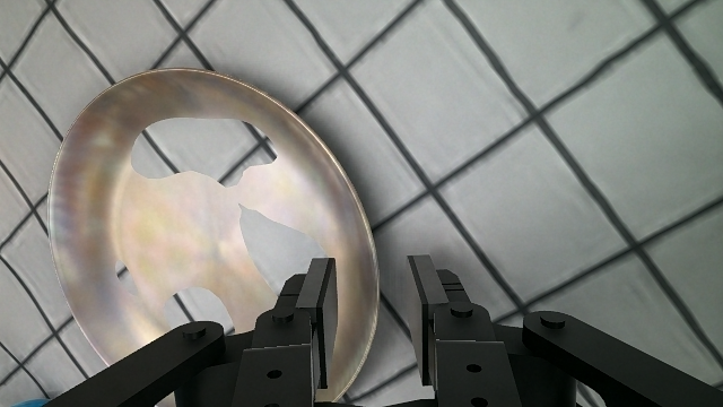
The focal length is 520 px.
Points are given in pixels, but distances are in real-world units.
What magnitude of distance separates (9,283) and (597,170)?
10.34 inches

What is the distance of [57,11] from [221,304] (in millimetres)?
129

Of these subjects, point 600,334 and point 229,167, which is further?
point 229,167

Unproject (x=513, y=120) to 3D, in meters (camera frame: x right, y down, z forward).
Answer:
(0.044, -0.024, 0.149)

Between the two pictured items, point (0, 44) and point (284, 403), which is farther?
point (0, 44)

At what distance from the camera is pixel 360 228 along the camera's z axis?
0.17m

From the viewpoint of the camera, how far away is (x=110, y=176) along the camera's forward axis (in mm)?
206

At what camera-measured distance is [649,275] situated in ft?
0.49

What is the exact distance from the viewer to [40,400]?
248mm

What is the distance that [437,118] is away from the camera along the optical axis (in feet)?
0.52

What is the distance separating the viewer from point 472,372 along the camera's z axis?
0.273 feet

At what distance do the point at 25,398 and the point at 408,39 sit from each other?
10.51 inches

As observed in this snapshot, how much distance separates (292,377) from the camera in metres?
0.08

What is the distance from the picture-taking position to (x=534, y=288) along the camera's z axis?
16.1 cm

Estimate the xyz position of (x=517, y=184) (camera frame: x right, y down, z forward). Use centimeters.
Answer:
(4.7, -0.6, 15.3)

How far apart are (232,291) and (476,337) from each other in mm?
121
